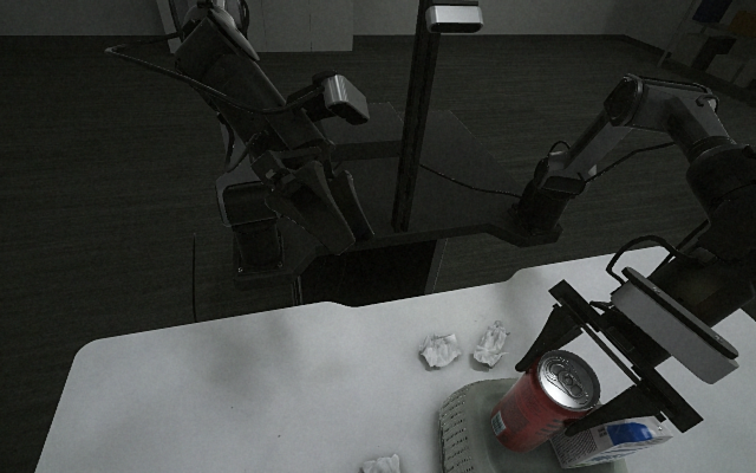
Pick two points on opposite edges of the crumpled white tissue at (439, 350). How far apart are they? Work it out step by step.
True size ≈ 5.4 cm
Endpoints: (433, 334), (446, 365)
Apparent size = √((446 - 433)² + (365 - 334)²) = 34 px
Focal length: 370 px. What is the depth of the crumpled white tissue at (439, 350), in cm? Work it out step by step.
Distance from the camera = focal length × true size / apparent size = 370 × 5.4 / 34 = 58.8 cm
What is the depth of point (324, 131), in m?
1.010
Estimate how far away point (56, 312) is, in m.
1.475
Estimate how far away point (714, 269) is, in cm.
29.4
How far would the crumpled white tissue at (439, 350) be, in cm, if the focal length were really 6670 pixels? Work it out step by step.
Distance from the camera = focal length × true size / apparent size = 6670 × 5.4 / 34 = 1059.4 cm
